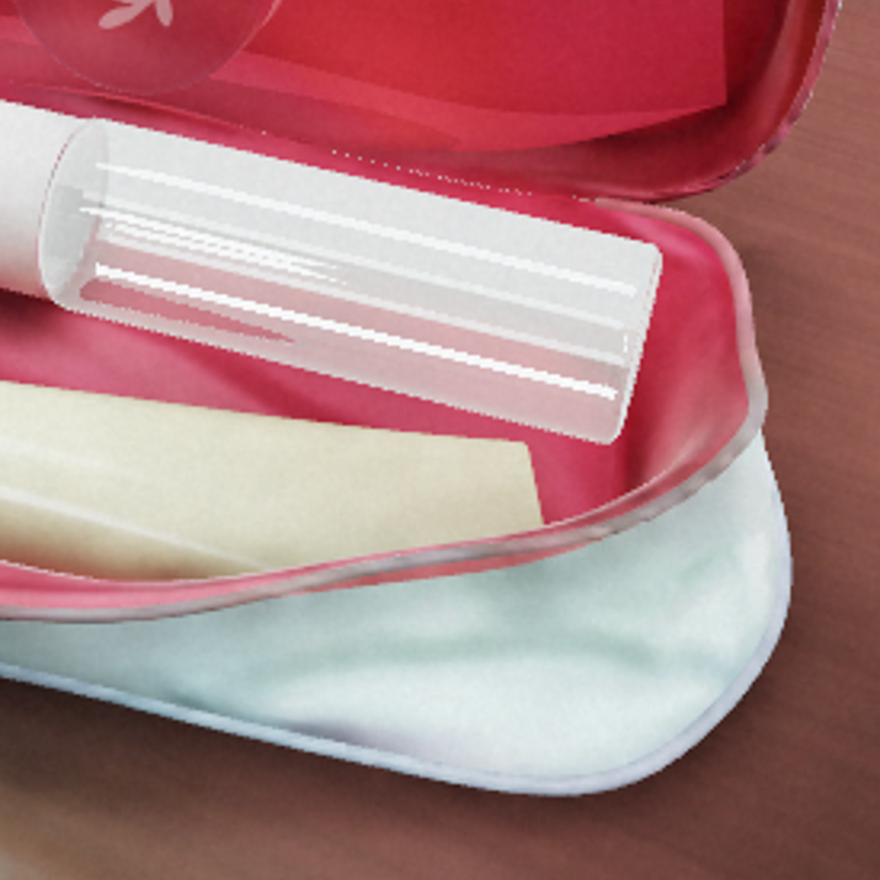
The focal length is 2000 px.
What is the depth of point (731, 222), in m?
0.43
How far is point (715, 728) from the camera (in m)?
0.32
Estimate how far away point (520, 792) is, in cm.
30.5
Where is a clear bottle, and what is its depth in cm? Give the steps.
Position in the image: (420, 305)
Endpoints: (48, 199), (642, 347)
Size in the image = √((642 − 48)² + (347 − 199)²) = 612 px
True size ≈ 10.9 cm
Depth = focal length × true size / size in the image = 2000 × 10.9 / 612 = 35.6 cm
